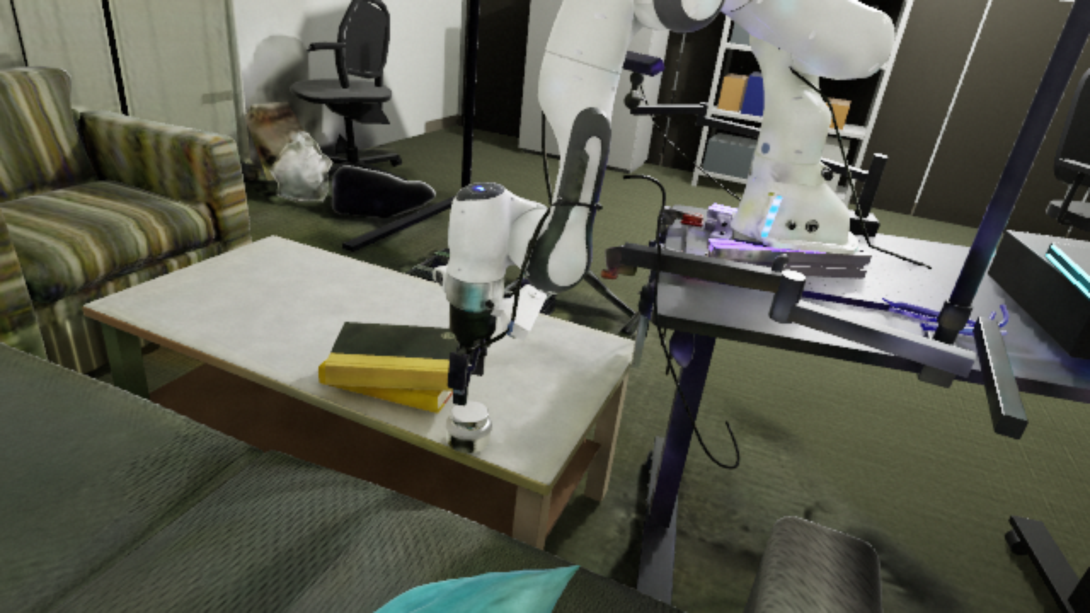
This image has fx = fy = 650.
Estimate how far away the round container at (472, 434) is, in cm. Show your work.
True size ≈ 7.3 cm
Opposite edges: (446, 433), (490, 435)
Apparent size = √((490 - 446)² + (435 - 433)²) = 44 px
Depth = focal length · true size / apparent size = 650 · 7.3 / 44 = 107.8 cm
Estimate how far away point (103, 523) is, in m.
0.980
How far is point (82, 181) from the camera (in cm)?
210.9
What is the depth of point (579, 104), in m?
0.860
